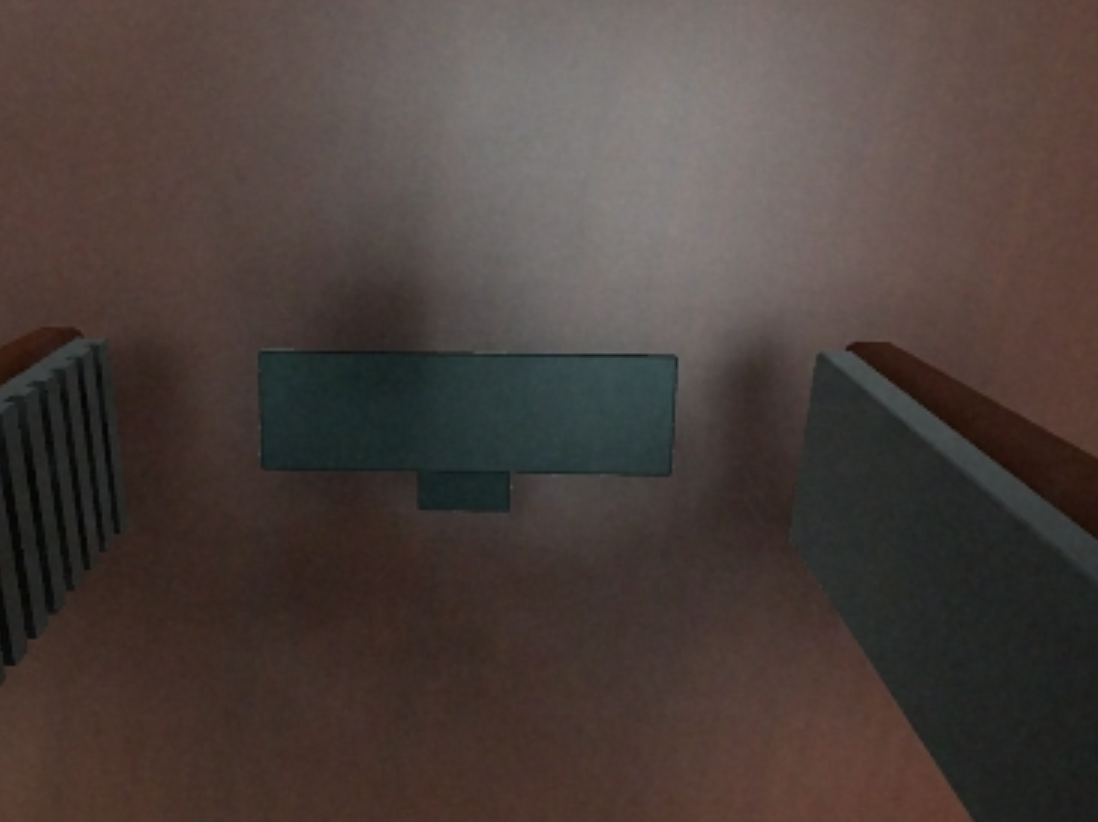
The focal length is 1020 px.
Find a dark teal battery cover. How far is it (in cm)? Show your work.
Pixel: (352, 418)
Opposite edges: (261, 432), (675, 432)
Size in the image = 675 − 261 = 414 px
True size ≈ 5.3 cm
Distance = focal length × true size ÷ size in the image = 1020 × 5.3 ÷ 414 = 13.1 cm
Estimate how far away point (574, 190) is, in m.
0.127
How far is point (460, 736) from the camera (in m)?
0.142
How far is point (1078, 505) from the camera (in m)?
0.061
